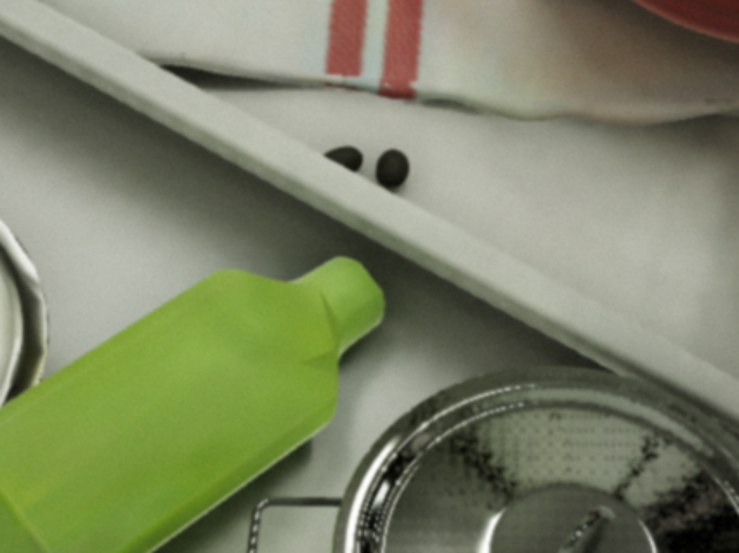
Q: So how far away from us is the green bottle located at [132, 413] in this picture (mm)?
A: 517 mm
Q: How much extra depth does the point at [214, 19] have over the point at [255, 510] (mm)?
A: 101 mm
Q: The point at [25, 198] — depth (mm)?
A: 591 mm
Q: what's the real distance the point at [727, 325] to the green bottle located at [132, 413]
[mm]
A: 150 mm
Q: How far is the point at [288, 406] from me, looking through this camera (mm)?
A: 536 mm
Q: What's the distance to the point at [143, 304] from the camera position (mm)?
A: 575 mm
